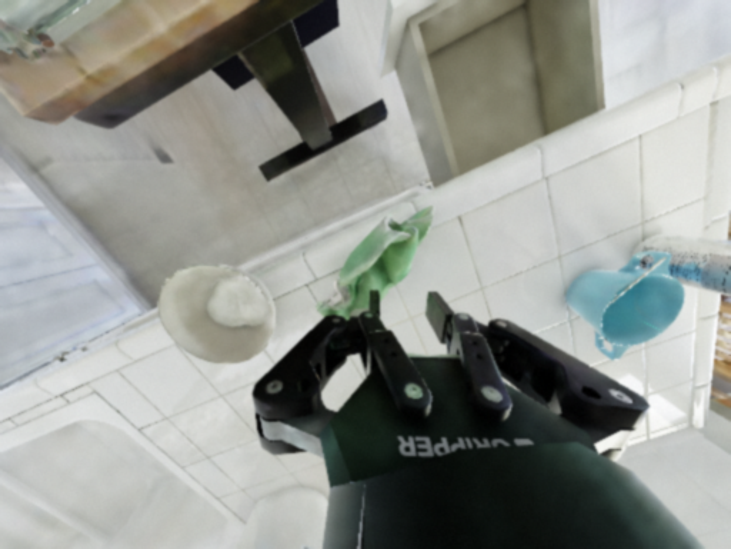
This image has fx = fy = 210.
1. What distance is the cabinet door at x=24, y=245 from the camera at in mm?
884 mm
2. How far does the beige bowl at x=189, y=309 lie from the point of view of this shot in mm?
268 mm
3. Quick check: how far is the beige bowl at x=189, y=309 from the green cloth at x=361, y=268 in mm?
242 mm
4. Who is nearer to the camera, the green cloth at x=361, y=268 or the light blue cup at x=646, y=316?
the green cloth
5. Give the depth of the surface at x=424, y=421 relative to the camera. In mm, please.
68 mm
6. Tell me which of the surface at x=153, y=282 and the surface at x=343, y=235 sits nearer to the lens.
the surface at x=343, y=235
